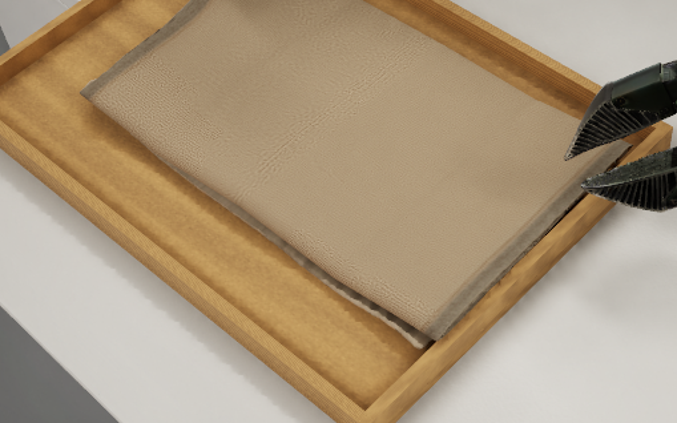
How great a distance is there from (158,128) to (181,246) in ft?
0.317

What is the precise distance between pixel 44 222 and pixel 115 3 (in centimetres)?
20.9

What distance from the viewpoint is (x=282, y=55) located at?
93.9 cm

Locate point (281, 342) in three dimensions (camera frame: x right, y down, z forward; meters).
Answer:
(-0.036, 0.082, 0.798)

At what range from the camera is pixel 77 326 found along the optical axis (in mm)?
830

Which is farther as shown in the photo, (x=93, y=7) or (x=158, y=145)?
(x=93, y=7)

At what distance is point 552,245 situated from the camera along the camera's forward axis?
31.59 inches

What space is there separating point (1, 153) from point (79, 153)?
6.2 centimetres

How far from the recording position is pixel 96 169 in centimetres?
90.2

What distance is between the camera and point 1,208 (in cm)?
89.9

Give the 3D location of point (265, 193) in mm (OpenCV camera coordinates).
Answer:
(-48, -12, 847)

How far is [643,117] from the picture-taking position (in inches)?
30.23

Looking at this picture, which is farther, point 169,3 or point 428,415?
point 169,3

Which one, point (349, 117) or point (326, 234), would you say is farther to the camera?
point (349, 117)

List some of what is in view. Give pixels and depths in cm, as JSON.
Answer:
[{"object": "wooden tray", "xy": [275, 359], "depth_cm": 77.6}, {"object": "brown towel", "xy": [377, 129], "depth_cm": 88.0}]

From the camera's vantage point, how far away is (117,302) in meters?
0.839

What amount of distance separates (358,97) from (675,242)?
0.785ft

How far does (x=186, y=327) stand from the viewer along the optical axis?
0.821 meters
